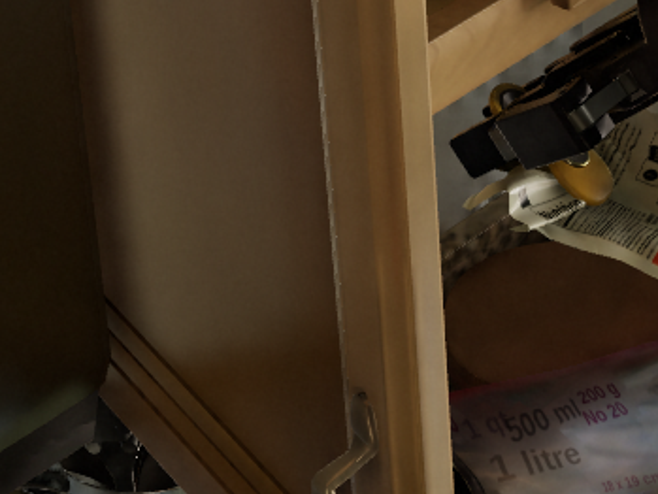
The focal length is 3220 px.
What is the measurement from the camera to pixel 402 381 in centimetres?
108.0

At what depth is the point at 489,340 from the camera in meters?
2.113

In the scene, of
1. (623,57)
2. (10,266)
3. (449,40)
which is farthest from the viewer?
(449,40)

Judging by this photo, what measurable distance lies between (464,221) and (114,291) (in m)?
0.874

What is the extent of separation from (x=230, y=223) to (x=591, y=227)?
30.8cm

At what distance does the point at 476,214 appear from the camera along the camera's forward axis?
2.198 metres

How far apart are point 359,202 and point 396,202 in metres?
0.019

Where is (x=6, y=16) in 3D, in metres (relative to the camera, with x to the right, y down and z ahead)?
(-0.122, -0.087, 1.214)

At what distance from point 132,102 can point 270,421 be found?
5.27 inches

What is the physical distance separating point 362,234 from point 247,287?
146 mm

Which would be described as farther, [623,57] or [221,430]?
[623,57]

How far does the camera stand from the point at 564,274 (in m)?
2.170

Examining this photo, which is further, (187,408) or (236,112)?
(187,408)

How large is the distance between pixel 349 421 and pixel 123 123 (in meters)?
0.188

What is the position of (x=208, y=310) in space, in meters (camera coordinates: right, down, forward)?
(-0.047, 0.024, 1.244)

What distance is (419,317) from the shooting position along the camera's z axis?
1.064 metres

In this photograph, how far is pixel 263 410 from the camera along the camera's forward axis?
122.7 centimetres

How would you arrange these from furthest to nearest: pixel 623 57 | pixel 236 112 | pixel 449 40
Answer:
1. pixel 449 40
2. pixel 623 57
3. pixel 236 112

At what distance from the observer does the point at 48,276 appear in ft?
4.217

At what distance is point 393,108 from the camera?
1017 millimetres

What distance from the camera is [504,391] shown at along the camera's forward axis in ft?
6.676

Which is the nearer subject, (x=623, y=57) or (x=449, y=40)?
(x=623, y=57)

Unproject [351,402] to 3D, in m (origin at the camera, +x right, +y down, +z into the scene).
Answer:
(0.008, 0.053, 1.108)
